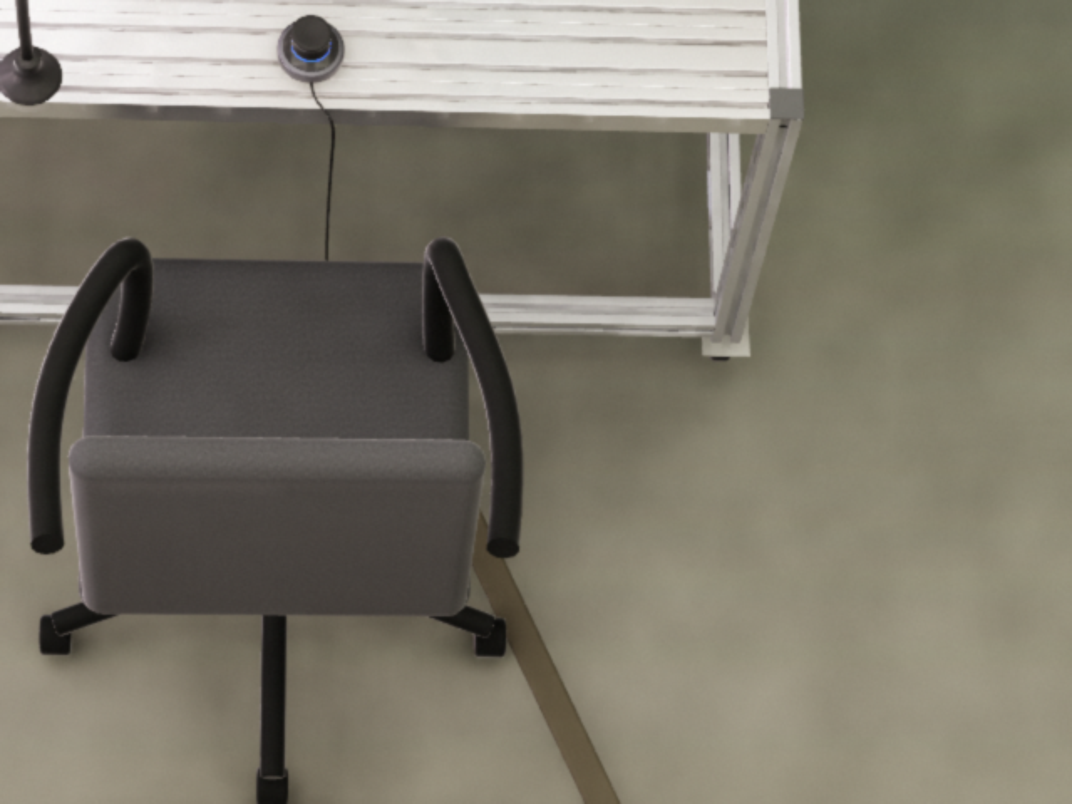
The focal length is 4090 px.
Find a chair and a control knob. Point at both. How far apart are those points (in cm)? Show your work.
Chair: pixel (334, 489), depth ~ 433.4 cm
Control knob: pixel (298, 52), depth ~ 469.0 cm
Difference in the image plane ~ 49.8 cm
Depth difference = 469.0 - 433.4 = 35.6 cm
Straight-line distance = sqrt(difference in the image plane**2 + depth difference**2) = sqrt(49.8**2 + 35.6**2) = 61.2 cm
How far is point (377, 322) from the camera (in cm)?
492.3
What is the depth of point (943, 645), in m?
5.320
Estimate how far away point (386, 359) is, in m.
4.905
